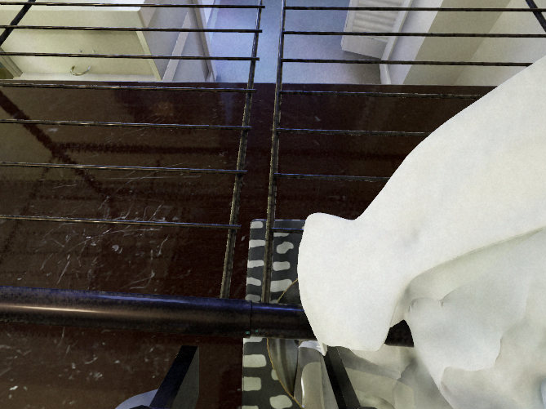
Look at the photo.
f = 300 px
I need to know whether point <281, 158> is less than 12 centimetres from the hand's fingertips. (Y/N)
N

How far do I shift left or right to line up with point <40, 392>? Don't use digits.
left: seventeen centimetres

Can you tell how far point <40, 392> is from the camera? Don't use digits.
twenty-two centimetres

